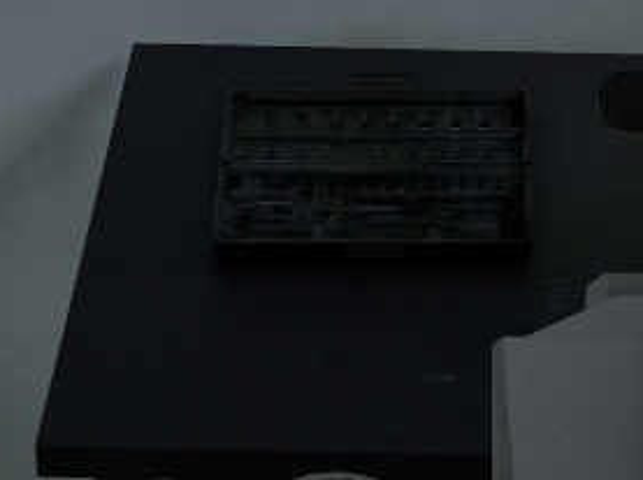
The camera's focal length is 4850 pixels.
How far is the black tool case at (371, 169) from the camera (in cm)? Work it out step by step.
True span ≈ 22.4 cm
Edge pixels: (221, 169), (528, 169)
Span in the image = 528 - 221 = 307 px
Distance = focal length × true span / span in the image = 4850 × 22.4 / 307 = 353.9 cm
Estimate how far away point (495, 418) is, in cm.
219.0
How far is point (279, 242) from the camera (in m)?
3.440
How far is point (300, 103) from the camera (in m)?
3.652
